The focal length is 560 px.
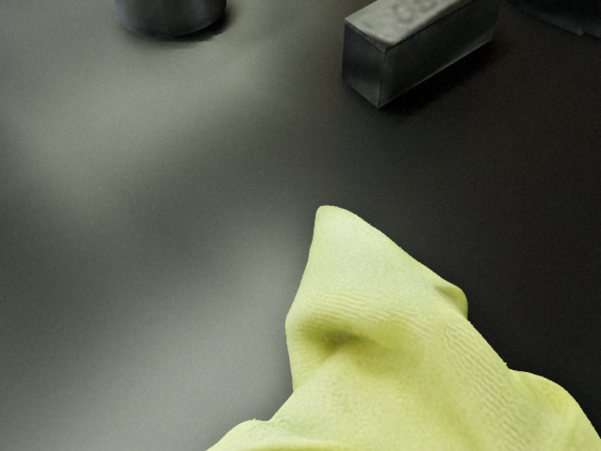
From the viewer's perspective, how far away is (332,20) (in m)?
0.438

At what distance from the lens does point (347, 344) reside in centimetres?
23.1

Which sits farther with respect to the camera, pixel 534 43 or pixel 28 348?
pixel 534 43

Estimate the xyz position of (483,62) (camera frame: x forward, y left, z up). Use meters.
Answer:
(0.398, -0.129, 0.115)

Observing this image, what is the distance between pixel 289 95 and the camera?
0.378 meters

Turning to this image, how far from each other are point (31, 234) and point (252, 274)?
12.3cm

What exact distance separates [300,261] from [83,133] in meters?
0.170

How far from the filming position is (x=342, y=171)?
33.0 centimetres

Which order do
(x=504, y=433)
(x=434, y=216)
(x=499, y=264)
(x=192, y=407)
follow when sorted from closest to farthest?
(x=504, y=433), (x=192, y=407), (x=499, y=264), (x=434, y=216)

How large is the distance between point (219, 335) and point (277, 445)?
86 mm

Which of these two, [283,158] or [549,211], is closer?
[549,211]

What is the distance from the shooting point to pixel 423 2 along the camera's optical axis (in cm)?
36.6

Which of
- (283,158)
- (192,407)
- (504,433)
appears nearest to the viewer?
(504,433)

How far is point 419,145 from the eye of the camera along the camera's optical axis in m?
0.344

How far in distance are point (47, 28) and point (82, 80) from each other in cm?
8.1

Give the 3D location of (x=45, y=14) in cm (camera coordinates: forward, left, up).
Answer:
(45.0, 20.3, 16.8)

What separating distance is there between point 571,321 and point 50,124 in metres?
0.323

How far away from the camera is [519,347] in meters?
0.256

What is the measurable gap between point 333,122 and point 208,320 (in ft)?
0.517

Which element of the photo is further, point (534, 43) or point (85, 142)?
point (534, 43)

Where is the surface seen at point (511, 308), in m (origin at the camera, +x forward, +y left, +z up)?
(0.269, -0.100, -0.040)

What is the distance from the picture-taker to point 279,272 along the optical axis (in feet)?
0.934

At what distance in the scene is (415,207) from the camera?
12.25 inches
